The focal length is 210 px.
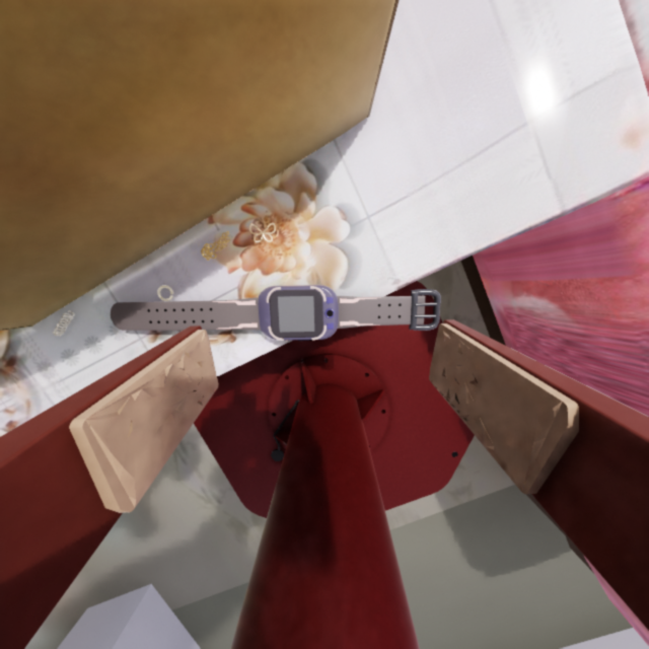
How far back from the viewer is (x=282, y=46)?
0.259 feet

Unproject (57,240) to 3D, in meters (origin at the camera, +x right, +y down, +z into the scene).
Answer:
(-0.135, -0.042, 0.108)

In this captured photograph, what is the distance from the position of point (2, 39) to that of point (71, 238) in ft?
0.297

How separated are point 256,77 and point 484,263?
37.4 centimetres

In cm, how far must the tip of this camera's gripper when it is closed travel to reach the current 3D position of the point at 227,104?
11.0

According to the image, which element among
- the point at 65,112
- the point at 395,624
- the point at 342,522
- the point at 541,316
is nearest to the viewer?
the point at 65,112

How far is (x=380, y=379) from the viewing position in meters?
0.436

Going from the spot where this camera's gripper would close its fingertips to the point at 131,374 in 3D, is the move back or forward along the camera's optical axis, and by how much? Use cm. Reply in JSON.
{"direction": "back", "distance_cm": 3.0}

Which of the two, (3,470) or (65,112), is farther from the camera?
(65,112)

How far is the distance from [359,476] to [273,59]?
307 mm

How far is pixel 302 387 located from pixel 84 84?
422 millimetres

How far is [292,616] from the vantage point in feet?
0.412

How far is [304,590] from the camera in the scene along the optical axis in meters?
0.135

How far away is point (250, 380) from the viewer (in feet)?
1.456

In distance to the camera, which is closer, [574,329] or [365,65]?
[365,65]

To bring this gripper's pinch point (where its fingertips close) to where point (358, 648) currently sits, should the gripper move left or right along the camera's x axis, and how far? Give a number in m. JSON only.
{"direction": "right", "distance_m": 0.018}

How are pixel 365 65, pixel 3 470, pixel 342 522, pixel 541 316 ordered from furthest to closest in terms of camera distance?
1. pixel 541 316
2. pixel 342 522
3. pixel 365 65
4. pixel 3 470

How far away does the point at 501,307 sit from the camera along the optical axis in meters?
0.341

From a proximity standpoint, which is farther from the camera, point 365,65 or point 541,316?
point 541,316

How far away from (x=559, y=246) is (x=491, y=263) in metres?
0.101

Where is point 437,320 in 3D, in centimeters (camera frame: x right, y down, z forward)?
(8.7, -0.3, 16.3)

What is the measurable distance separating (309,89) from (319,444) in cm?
30.5

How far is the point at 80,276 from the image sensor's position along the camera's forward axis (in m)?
0.148

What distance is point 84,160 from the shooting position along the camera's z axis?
79 millimetres

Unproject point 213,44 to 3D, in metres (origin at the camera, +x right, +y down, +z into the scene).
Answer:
(-0.035, -0.089, 0.068)

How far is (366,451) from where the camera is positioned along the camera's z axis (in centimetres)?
28.4

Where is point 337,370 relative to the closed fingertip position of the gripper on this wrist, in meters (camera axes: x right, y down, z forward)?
(0.025, 0.081, 0.352)
